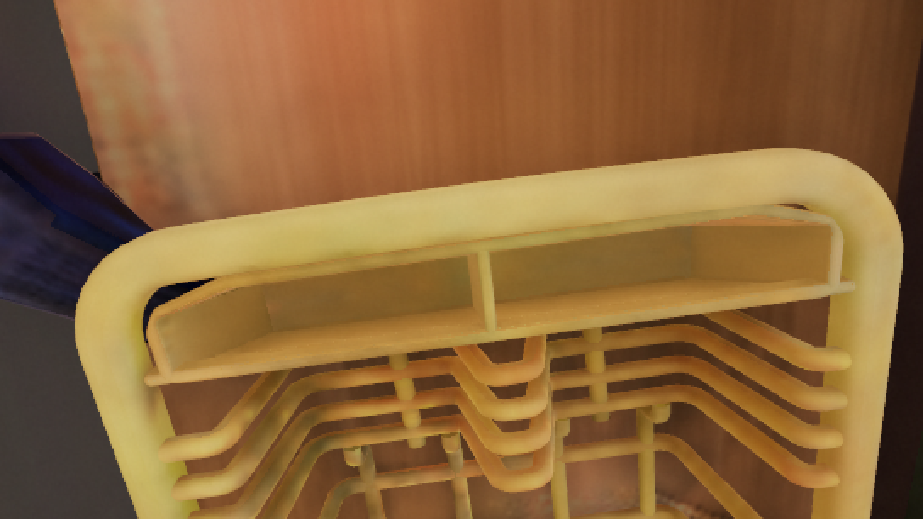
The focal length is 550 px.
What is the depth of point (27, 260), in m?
0.096
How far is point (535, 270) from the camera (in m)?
0.125
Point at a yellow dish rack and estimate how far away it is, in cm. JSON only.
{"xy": [443, 294], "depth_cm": 12.6}
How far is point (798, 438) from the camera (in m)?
0.100
